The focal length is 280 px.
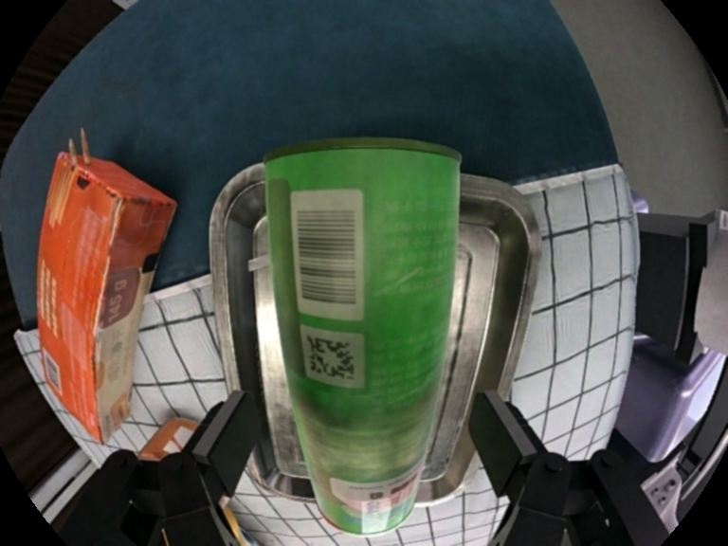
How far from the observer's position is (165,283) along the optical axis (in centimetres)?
15.7

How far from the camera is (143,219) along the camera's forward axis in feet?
0.37

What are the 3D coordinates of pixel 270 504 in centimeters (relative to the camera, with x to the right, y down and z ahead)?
(-9.4, 23.2, 19.9)

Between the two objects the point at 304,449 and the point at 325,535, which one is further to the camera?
the point at 325,535

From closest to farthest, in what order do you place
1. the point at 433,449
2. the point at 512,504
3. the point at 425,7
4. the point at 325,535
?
1. the point at 512,504
2. the point at 425,7
3. the point at 433,449
4. the point at 325,535

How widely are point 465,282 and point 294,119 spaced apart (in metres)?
0.14

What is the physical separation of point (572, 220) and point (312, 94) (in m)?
0.18

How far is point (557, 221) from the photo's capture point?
0.479 ft

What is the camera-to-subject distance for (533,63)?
12.6 centimetres

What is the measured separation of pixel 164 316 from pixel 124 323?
31mm

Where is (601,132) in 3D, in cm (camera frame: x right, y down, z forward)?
(17.7, -10.5, 13.4)

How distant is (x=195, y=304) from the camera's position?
6.13 inches

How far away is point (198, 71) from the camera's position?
0.419 feet

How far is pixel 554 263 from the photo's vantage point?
152mm

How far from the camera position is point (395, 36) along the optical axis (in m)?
0.13

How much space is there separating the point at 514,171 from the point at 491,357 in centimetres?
11.5

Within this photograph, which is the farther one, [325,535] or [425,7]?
[325,535]
